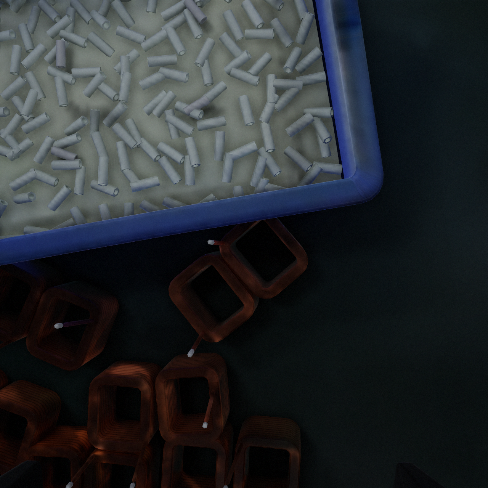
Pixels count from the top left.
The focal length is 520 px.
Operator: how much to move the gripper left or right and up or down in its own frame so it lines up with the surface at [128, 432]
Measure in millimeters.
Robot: 42 to the left; 58 down
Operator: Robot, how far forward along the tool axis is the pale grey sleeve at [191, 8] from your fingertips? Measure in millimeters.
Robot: 107
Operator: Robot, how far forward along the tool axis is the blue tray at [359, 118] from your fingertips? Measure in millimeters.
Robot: 75
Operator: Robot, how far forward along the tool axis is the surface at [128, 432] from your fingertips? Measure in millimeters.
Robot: 92
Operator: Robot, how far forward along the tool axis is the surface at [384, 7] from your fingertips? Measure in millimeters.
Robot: 141
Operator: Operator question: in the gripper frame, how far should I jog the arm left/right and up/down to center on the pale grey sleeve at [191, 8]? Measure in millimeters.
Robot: 13 to the left; 103 up
